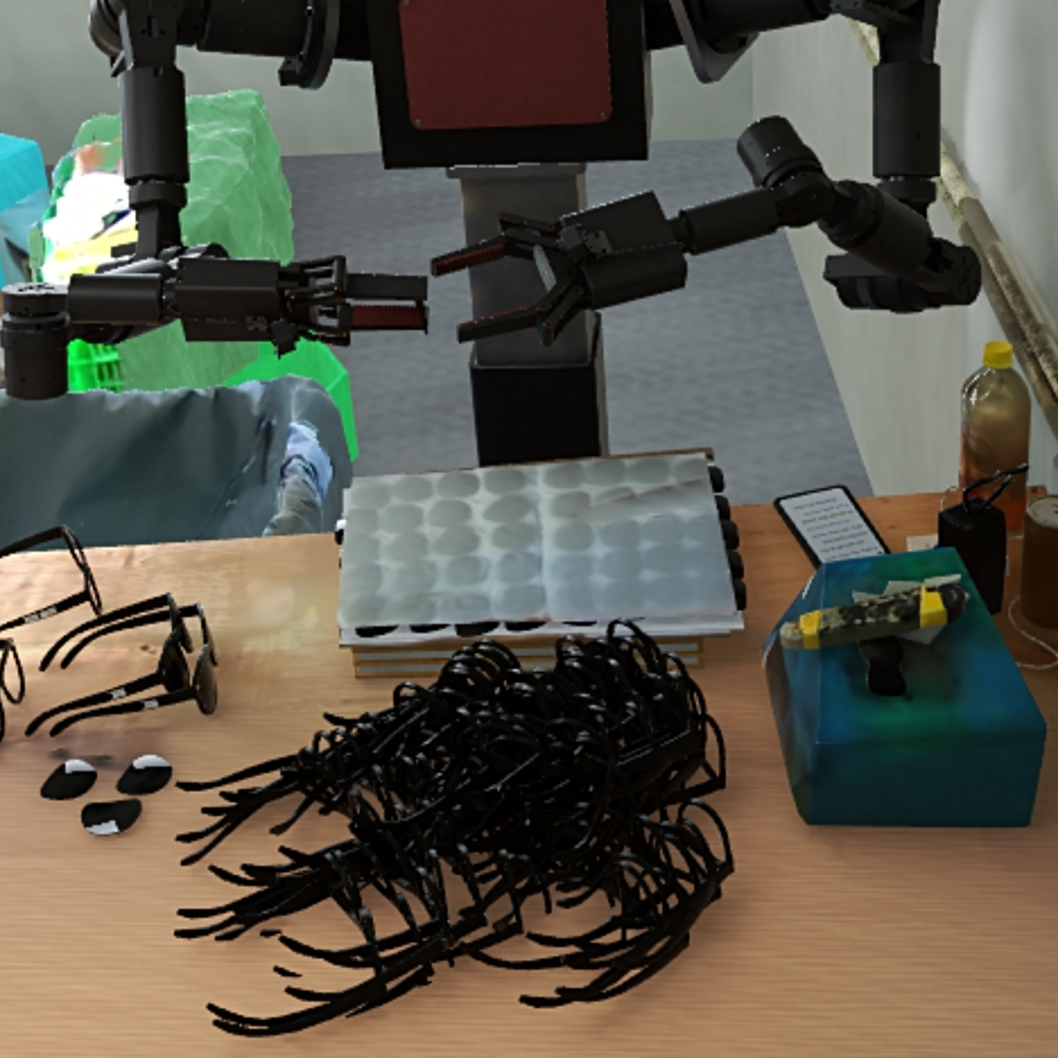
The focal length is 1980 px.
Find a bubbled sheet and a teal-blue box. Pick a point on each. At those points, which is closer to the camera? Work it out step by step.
Bubbled sheet: at (466, 570), depth: about 200.2 cm
Teal-blue box: at (946, 769), depth: about 164.8 cm
Comparison: 164.8 < 200.2
Closer to the camera: teal-blue box
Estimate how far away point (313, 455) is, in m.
2.44
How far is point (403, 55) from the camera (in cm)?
228.2
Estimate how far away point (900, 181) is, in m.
2.16
